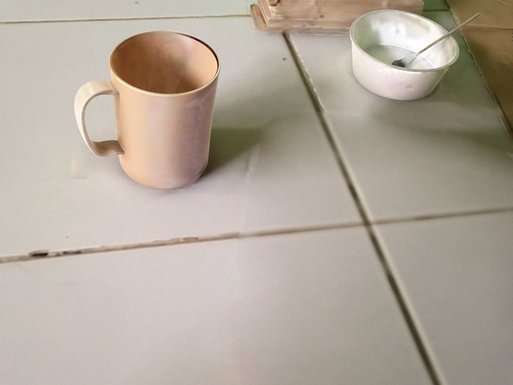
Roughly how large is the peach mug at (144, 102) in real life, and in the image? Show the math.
Physical span ≈ 12.1 cm
Opposite edges: (134, 180), (154, 30)
Apparent span = √((154 - 134)² + (180 - 30)²) = 151 px
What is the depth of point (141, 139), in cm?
52.4
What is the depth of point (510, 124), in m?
0.676
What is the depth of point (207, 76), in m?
0.552
